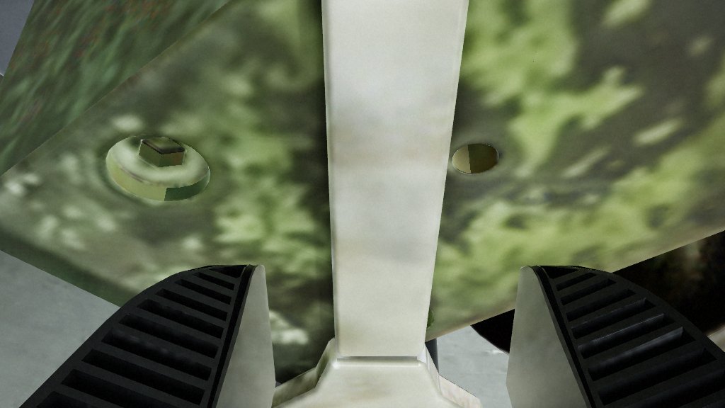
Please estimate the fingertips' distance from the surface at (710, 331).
About 7.8 centimeters
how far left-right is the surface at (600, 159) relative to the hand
Right by 3.5 centimeters
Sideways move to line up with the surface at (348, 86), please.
Left by 0.6 centimeters
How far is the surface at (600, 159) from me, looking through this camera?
About 12.7 centimeters
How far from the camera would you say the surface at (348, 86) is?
About 10.3 centimeters
